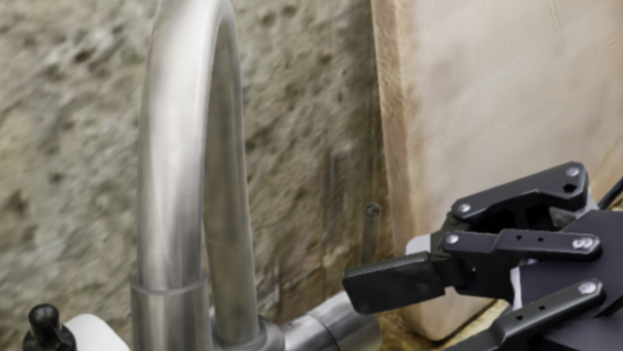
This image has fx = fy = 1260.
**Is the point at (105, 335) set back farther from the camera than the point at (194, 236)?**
Yes

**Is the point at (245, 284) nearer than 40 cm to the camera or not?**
No

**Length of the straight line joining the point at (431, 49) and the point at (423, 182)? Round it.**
Approx. 8 cm

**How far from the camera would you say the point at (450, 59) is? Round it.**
Approx. 71 cm

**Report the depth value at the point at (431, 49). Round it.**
Approx. 69 cm

